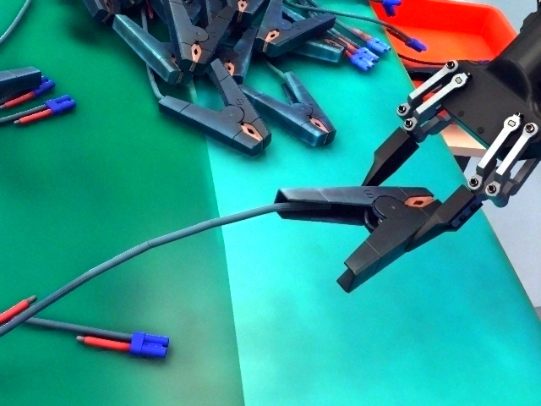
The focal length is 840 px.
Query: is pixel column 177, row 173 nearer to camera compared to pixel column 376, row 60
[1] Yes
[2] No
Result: [1] Yes
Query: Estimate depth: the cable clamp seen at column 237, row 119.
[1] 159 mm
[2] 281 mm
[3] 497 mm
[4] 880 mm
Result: [4] 880 mm
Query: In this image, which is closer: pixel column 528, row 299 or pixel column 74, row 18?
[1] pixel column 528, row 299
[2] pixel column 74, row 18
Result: [1] pixel column 528, row 299
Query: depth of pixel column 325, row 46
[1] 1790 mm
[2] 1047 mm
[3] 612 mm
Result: [2] 1047 mm
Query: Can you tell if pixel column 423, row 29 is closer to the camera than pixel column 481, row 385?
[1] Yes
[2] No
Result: [2] No
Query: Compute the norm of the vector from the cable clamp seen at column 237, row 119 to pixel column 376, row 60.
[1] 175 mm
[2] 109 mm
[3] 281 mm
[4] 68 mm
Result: [3] 281 mm
